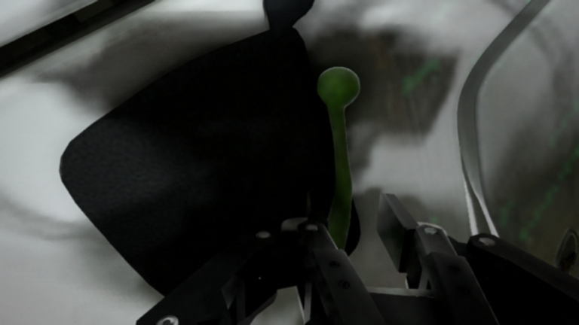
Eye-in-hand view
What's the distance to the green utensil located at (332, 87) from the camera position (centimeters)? 13.3
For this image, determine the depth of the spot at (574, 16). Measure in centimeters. 17.3
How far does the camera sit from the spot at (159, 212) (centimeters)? 17.4
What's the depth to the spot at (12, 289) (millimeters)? 257
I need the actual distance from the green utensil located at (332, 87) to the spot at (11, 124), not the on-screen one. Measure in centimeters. 15.7
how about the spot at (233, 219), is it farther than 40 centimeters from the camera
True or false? False.
